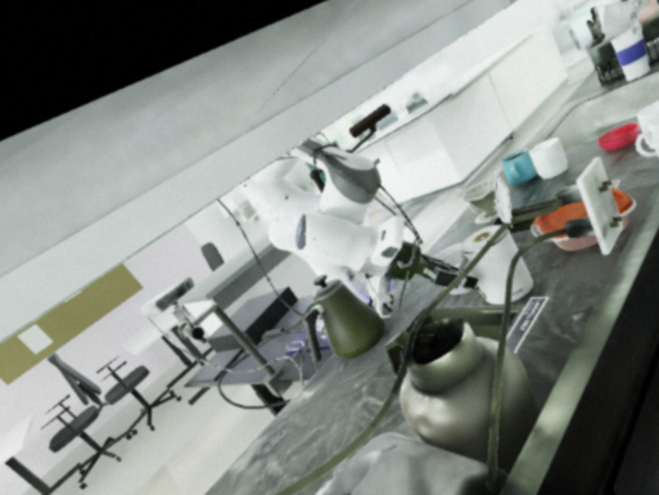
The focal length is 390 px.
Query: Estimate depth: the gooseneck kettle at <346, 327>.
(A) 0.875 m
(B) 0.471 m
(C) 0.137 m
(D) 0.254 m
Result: (A)
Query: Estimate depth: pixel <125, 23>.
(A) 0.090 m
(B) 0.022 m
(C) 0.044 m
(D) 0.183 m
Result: (D)
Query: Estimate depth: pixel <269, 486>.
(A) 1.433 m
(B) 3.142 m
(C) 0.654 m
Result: (C)
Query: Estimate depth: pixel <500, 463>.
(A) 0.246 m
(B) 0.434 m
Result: (B)
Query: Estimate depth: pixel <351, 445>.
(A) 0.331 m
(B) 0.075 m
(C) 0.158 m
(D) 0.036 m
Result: (A)
